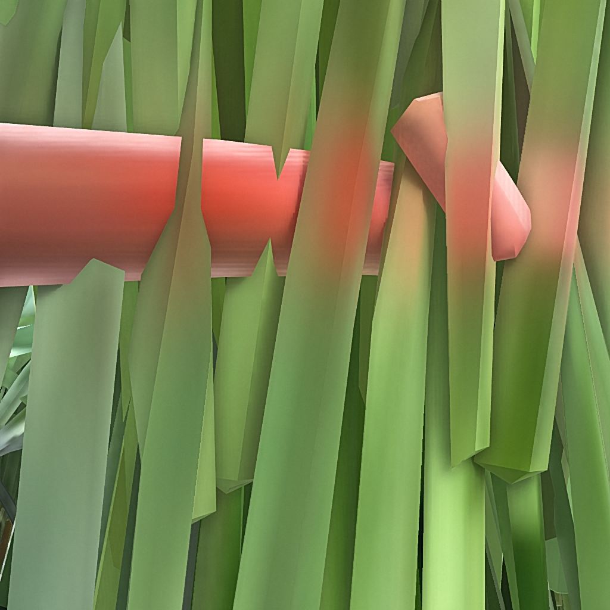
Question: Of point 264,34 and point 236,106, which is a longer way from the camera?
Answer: point 236,106

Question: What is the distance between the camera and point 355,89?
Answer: 38 millimetres

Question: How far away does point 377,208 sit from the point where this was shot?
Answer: 41 millimetres

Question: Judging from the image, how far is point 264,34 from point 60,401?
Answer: 25 millimetres

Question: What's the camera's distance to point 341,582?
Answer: 48 millimetres

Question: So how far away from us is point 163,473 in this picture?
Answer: 32 millimetres

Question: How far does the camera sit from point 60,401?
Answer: 30 millimetres

